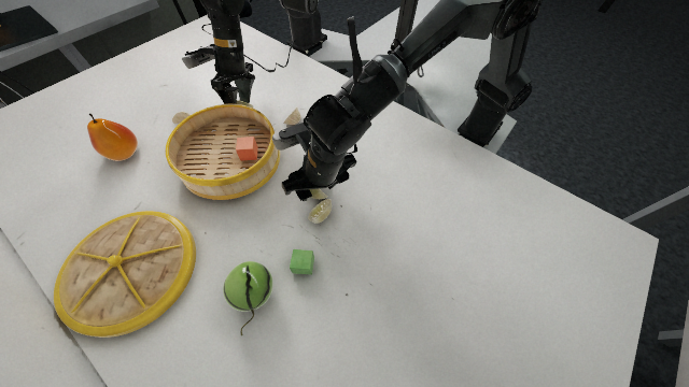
- the orange toy pear seen at (101, 134) to the bamboo steamer lid seen at (139, 245) dist: 264 millimetres
- the orange toy pear seen at (101, 134) depth (from camera): 559 millimetres
- the yellow green dumpling seen at (319, 216) camera distance: 526 millimetres
- estimated 3D distance, the green cube seen at (298, 256) to the salmon pink cube seen at (249, 144): 260 millimetres
- depth of the green toy watermelon seen at (255, 288): 410 millimetres
- farthest of the spot at (630, 180) and the salmon pink cube seen at (249, 144): the spot at (630, 180)
- the yellow green dumpling seen at (319, 216) to the spot at (630, 180) straight line: 1956 millimetres
- the spot at (412, 380) z distance from camera: 410 millimetres
